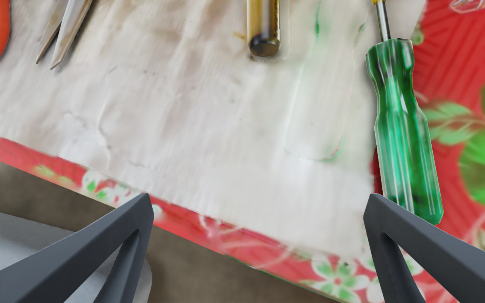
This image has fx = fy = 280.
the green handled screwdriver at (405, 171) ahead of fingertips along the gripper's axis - 3.7 cm
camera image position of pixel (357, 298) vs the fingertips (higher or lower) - lower
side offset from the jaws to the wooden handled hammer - right: 0.4 cm
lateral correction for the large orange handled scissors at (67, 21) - left: 12.6 cm
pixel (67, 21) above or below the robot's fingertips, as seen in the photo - above
